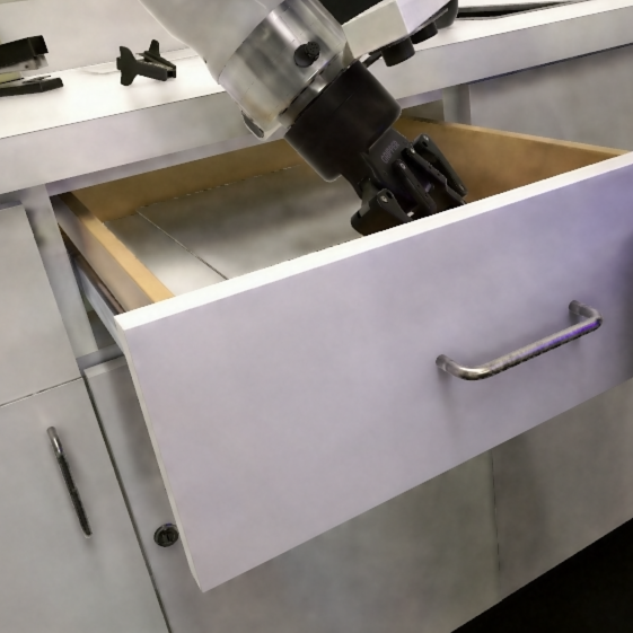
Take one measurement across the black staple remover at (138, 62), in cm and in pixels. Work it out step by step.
True size ≈ 4.8 cm
Edge pixels: (116, 65), (165, 59)
Size in the image = √((165 - 116)² + (65 - 59)²) = 49 px
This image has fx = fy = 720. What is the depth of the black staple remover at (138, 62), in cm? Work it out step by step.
Distance = focal length × true size / size in the image = 720 × 4.8 / 49 = 70.5 cm
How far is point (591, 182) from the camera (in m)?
0.419
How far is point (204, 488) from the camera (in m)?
0.350
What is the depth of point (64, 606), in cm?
67.5
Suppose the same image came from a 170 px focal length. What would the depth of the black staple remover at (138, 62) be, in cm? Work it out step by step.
Distance = focal length × true size / size in the image = 170 × 4.8 / 49 = 16.7 cm
